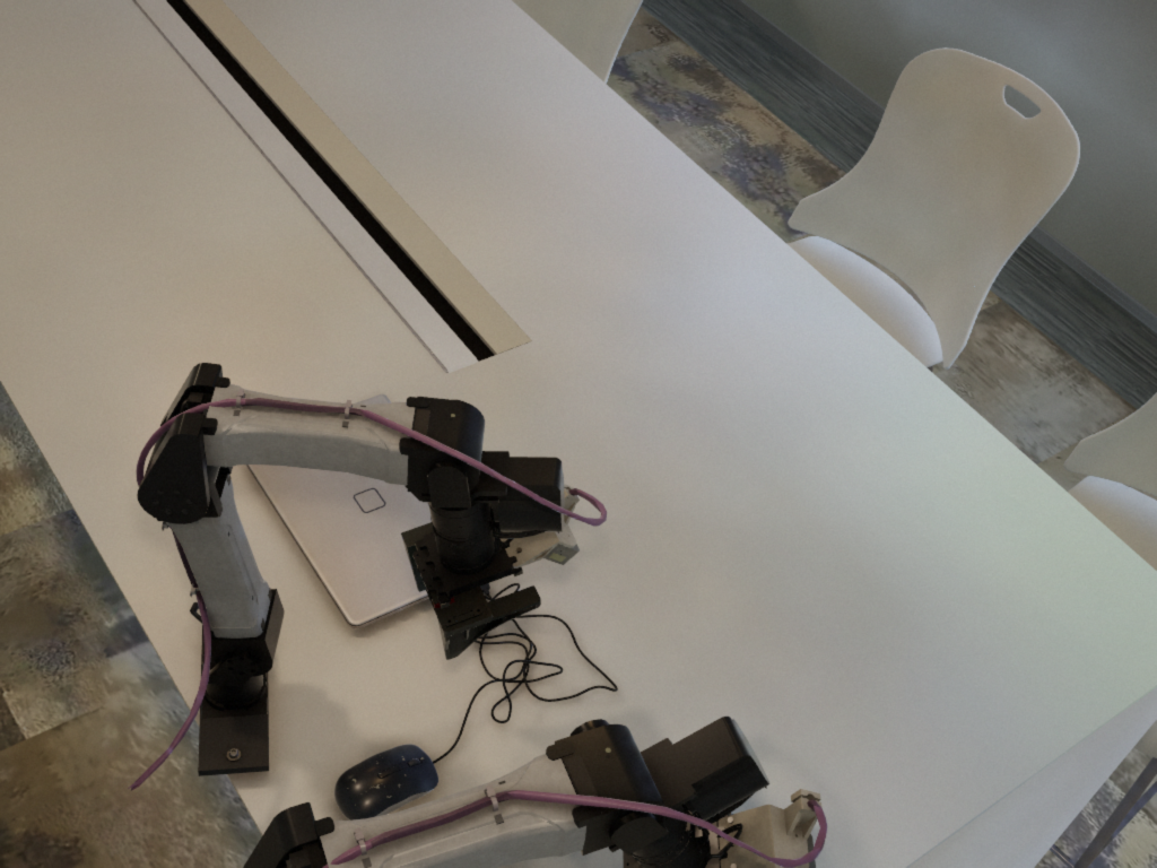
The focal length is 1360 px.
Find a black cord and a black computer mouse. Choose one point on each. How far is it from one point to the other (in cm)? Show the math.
Black cord: at (524, 666), depth ≈ 161.2 cm
Black computer mouse: at (397, 777), depth ≈ 146.4 cm
Offset across the image ≈ 16.1 cm
Depth offset = 161.2 − 146.4 = 14.8 cm
Total distance = √(offset across the image² + depth offset²) = √(16.1² + 14.8²) = 21.9 cm
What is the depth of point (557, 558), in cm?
136.5
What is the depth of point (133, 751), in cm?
262.6
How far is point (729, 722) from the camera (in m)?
1.038
